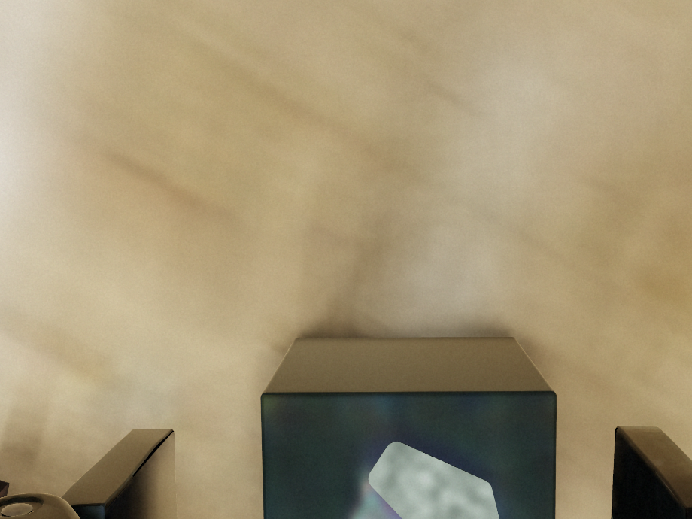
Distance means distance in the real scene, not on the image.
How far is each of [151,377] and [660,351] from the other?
0.12 meters

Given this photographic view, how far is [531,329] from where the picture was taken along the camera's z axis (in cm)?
19.1

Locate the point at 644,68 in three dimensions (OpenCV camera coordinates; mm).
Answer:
(65, -41, 185)

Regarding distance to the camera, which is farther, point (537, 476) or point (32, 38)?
point (32, 38)

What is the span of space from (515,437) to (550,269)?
0.189 feet

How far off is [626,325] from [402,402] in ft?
0.24

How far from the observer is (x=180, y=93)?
0.19 meters

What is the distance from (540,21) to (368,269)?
65mm

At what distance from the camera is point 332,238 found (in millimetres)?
191

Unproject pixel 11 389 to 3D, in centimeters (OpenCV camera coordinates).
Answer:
(-7.6, 2.9, 19.8)

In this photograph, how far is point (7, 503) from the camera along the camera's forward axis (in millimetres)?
104

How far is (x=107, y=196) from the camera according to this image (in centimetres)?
19.3

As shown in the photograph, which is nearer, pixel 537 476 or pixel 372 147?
pixel 537 476

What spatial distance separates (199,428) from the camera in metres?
0.20

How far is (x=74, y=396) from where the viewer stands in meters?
0.20

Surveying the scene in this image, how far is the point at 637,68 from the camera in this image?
18.5 cm

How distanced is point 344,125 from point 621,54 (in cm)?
6.2

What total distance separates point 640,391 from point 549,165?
5.5 centimetres

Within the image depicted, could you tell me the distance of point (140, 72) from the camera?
0.622 feet

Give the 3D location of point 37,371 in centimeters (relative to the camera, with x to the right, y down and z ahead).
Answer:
(-7.0, 2.5, 19.7)
